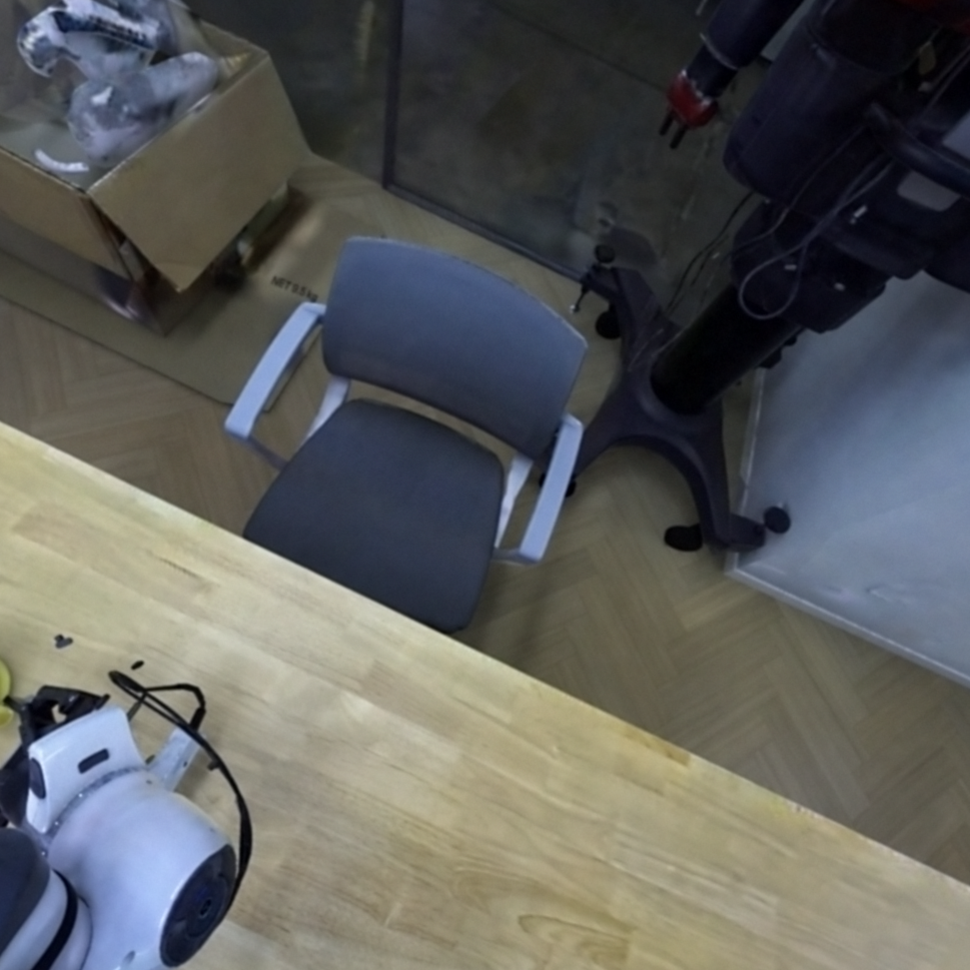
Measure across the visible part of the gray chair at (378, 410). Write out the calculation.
True size ≈ 58.8 cm
Opposite edges: (263, 355), (563, 498)
Apparent size = √((563 − 263)² + (498 − 355)²) = 332 px
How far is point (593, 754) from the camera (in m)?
0.699
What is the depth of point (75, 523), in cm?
67.5
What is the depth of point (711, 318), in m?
1.297
